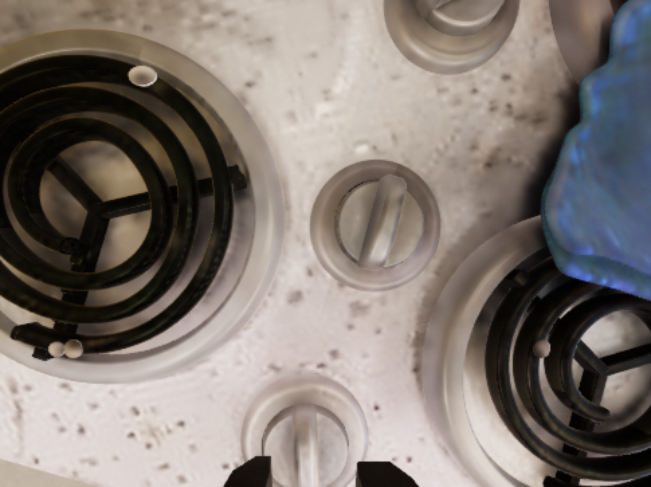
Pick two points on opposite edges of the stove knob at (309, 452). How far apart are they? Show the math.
Real size ≈ 3.5 cm
Endpoints: (272, 417), (337, 478)
Size in the image = √((337 − 272)² + (478 − 417)²) = 89 px
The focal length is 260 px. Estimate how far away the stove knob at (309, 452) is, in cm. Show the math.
Distance = focal length × real size ÷ size in the image = 260 × 3.5 ÷ 89 = 10.2 cm
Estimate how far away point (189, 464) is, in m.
0.11
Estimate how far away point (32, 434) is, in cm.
10.9
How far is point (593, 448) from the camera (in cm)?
9.5
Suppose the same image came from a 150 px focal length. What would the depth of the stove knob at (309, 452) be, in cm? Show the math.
Distance = focal length × real size ÷ size in the image = 150 × 3.5 ÷ 89 = 5.9 cm
